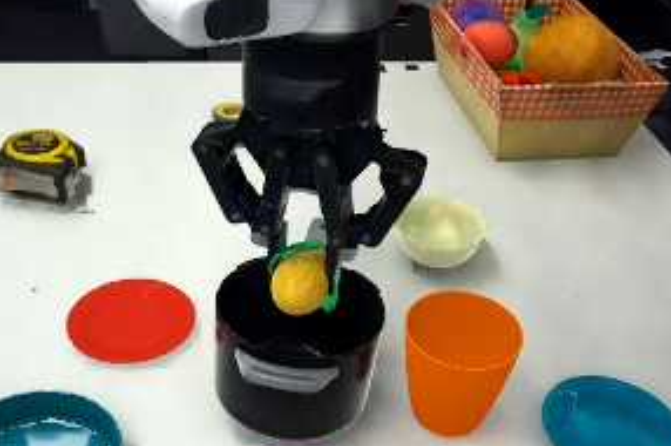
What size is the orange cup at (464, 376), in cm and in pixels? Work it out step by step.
True size ≈ 9.9 cm
Endpoints: (464, 291), (464, 436)
Size in the image = 436 − 291 = 145 px
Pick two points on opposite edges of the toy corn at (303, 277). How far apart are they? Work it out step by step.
True size ≈ 4.4 cm
Endpoints: (297, 242), (309, 312)
Size in the image = √((309 − 297)² + (312 − 242)²) = 71 px
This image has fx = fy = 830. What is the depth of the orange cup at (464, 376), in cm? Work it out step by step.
Distance = focal length × true size / size in the image = 830 × 9.9 / 145 = 56.7 cm
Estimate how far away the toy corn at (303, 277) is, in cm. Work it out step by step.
Distance = focal length × true size / size in the image = 830 × 4.4 / 71 = 51.4 cm
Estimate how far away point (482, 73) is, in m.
0.861
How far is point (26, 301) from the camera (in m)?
0.666
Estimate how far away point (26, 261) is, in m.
0.707
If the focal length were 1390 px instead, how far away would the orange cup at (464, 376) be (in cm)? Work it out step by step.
Distance = focal length × true size / size in the image = 1390 × 9.9 / 145 = 94.9 cm
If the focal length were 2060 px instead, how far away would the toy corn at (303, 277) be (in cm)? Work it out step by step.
Distance = focal length × true size / size in the image = 2060 × 4.4 / 71 = 127.7 cm
